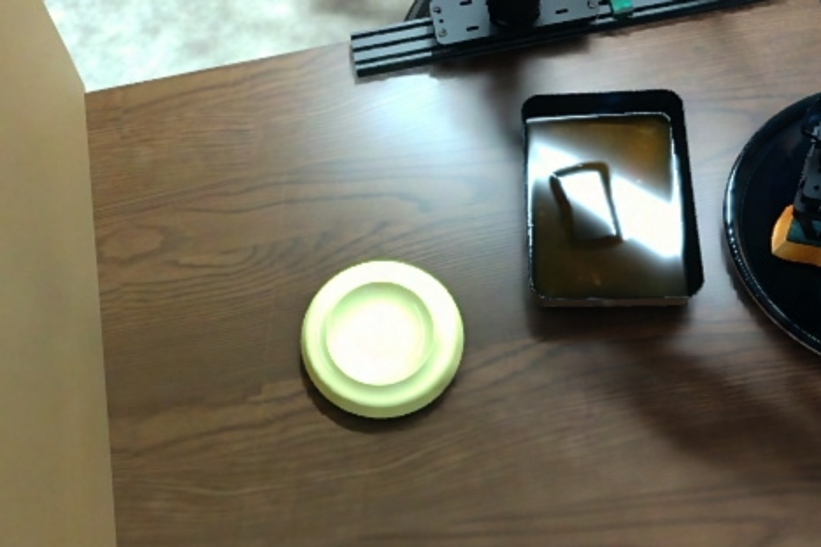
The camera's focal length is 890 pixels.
- the yellow plate width: 17.9 centimetres.
- the rectangular tray at <597, 197> est. width: 18.6 centimetres.
- measured distance the yellow plate at <371, 311> to the rectangular tray at <597, 197>: 30.3 centimetres.
